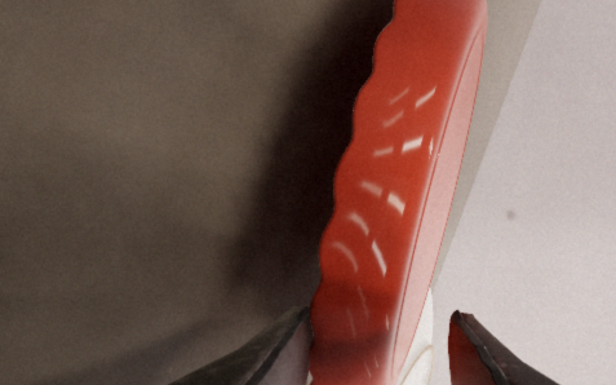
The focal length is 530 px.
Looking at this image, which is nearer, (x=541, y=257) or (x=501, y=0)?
(x=501, y=0)

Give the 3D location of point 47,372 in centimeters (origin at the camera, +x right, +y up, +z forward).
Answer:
(-5.2, -3.7, 11.2)

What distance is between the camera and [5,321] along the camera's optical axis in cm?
10.1

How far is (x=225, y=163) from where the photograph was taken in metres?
0.140

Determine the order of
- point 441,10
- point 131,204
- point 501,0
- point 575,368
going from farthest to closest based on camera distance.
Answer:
1. point 575,368
2. point 501,0
3. point 441,10
4. point 131,204

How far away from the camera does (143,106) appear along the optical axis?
113 millimetres

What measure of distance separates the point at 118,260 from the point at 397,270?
6.5 cm

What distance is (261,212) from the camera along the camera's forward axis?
16.2cm

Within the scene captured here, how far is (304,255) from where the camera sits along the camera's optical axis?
7.72 inches

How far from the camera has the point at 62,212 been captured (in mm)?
104

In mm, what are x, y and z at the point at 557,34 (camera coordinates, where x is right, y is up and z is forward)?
(210, 134, 428)

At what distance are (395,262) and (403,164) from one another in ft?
0.082

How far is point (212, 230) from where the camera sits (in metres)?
0.144

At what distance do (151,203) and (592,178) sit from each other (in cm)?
37.7

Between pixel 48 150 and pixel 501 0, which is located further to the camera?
pixel 501 0

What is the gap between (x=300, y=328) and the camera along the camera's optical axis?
126 mm
